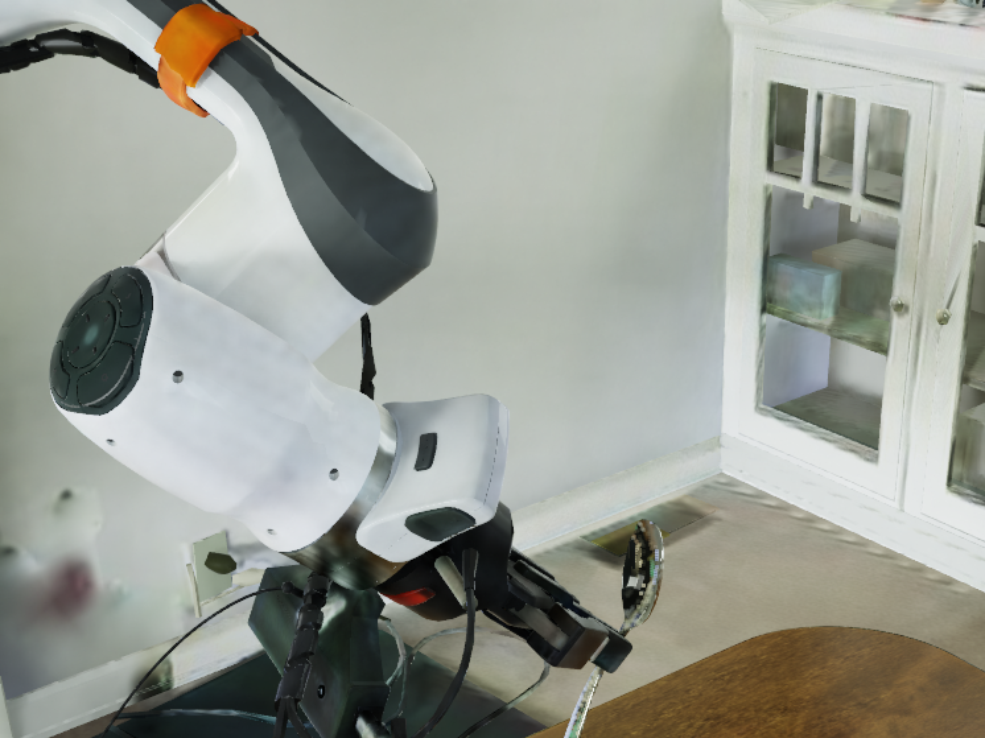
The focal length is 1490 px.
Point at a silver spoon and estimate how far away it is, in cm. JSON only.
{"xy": [642, 568], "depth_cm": 87.7}
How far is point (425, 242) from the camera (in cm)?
72.8
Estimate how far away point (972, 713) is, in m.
1.259
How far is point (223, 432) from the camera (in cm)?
65.1
